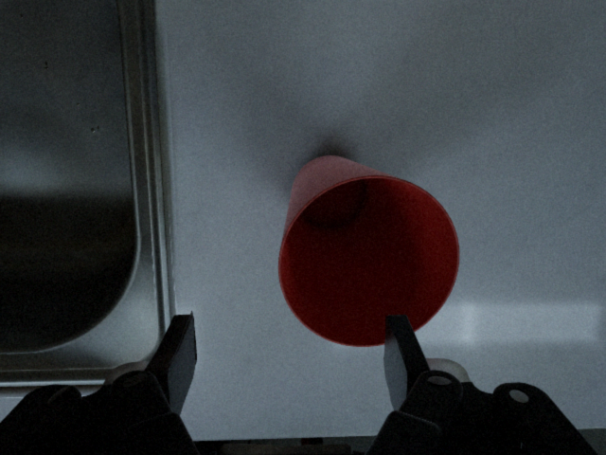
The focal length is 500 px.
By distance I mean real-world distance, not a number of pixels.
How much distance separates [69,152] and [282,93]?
308 mm

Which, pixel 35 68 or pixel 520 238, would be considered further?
pixel 35 68

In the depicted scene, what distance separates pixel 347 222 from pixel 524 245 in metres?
0.153

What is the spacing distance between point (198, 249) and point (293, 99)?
0.138m

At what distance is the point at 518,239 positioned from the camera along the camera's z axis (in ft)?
1.364

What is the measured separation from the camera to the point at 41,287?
53.8 centimetres

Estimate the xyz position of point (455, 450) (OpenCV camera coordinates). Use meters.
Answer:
(0.040, 0.059, 0.132)

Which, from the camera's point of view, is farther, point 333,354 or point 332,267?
point 333,354

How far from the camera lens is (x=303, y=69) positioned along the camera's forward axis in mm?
362

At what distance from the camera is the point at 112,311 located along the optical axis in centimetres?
42.7

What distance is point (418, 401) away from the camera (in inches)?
4.94

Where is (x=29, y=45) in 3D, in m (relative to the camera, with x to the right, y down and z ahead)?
(-0.284, -0.189, 0.520)

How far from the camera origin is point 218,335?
42.0 centimetres

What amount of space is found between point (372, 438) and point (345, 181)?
1.459 metres

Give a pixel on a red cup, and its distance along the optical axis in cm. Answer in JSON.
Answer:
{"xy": [343, 269], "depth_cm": 32.9}

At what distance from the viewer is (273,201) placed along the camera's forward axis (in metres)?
0.389

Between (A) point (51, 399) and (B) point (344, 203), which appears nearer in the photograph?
(A) point (51, 399)

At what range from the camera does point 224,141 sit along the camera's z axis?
0.373m
